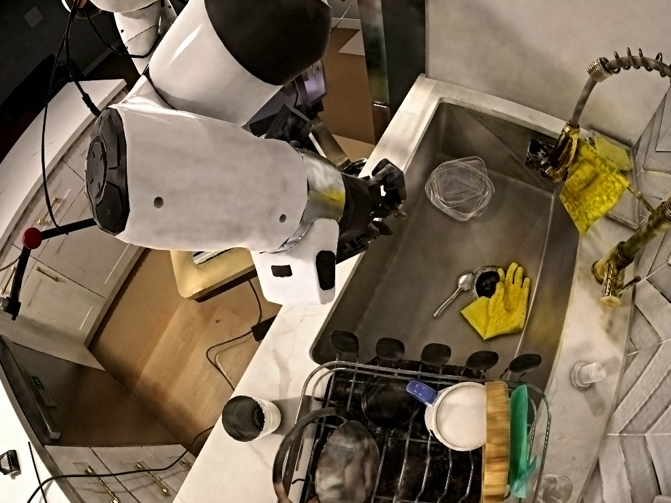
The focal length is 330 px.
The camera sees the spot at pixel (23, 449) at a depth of 0.494 metres.
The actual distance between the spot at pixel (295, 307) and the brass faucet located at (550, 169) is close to 0.513 metres.
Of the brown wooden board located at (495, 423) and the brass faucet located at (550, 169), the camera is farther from the brass faucet.
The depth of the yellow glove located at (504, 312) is 0.715 metres.
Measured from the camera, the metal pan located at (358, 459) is 0.340 metres away.
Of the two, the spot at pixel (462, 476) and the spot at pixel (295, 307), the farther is the spot at pixel (295, 307).
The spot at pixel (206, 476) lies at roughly 0.456 metres from the camera.
